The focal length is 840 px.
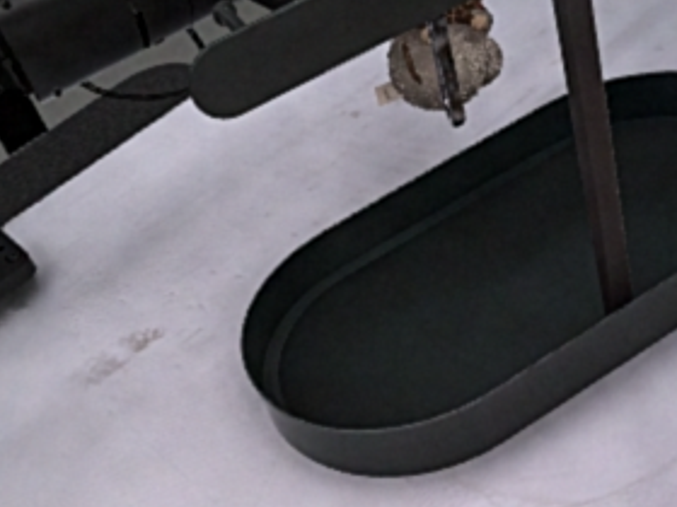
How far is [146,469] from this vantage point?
0.393m

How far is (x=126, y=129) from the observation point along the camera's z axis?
1126 millimetres

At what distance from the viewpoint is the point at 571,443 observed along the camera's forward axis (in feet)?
1.111

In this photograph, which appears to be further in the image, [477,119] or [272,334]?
[477,119]

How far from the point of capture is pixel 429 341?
0.400 metres

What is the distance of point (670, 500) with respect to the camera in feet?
1.009

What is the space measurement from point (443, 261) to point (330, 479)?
0.138 m

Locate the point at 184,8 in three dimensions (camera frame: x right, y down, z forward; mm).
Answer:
(-62, -98, 344)

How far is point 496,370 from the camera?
375mm

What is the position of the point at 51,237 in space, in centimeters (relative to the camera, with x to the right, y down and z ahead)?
(-19.9, -1.0, 58.2)

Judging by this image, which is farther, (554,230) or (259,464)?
(554,230)

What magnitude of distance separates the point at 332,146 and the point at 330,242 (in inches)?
5.29

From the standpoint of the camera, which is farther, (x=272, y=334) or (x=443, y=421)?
(x=272, y=334)

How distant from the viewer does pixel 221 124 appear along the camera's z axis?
636mm

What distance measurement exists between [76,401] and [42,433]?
0.024 meters

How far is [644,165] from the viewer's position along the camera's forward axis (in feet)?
1.491

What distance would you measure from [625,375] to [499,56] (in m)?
0.184
